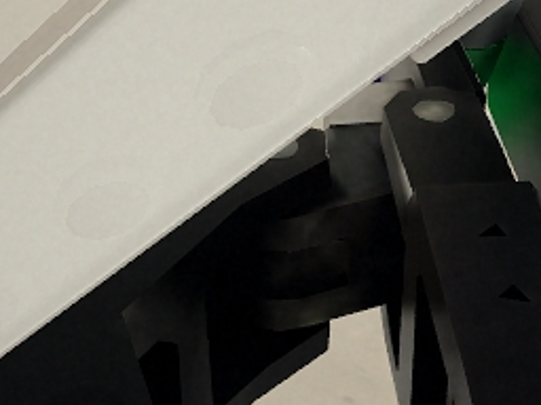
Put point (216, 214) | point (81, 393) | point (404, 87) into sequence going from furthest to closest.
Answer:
point (404, 87) → point (216, 214) → point (81, 393)

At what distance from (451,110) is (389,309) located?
0.02 metres

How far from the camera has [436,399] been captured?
114mm

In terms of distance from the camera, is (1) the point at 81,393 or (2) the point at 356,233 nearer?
(1) the point at 81,393

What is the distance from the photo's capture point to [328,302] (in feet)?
0.42

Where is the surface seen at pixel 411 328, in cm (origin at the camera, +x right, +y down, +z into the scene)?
(1.4, 1.2, 11.1)

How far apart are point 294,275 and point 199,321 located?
18 millimetres

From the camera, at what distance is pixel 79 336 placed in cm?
9.6

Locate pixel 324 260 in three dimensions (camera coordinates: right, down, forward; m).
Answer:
(0.006, 0.006, 0.127)

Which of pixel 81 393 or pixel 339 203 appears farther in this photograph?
pixel 339 203

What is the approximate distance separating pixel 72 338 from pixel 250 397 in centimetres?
3.4

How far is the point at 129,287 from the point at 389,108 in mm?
41

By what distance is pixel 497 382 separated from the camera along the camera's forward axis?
0.08 m

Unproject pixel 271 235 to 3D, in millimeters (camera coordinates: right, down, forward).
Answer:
(0, 3, 120)

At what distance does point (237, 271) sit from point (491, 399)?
0.171 feet

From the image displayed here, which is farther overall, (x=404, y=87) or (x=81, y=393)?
(x=404, y=87)

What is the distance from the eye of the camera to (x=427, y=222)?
0.10 m

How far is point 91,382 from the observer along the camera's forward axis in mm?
91

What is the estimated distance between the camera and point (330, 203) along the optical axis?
121 mm

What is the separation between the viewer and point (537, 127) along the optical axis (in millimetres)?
146

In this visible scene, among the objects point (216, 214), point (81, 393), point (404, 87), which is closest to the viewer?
point (81, 393)

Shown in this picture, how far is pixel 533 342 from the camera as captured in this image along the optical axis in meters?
0.09

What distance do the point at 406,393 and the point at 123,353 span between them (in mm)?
35
